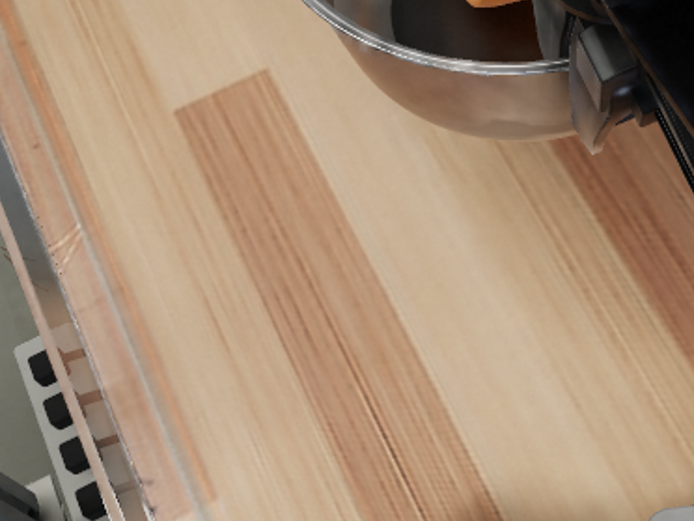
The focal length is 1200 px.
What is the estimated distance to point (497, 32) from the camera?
0.996 feet

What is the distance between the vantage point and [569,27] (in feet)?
0.755

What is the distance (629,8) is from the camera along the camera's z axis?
0.195m

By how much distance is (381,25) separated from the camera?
0.311m

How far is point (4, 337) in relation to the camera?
97.0cm

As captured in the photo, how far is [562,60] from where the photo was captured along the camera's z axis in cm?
23.9

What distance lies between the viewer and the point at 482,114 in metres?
0.267
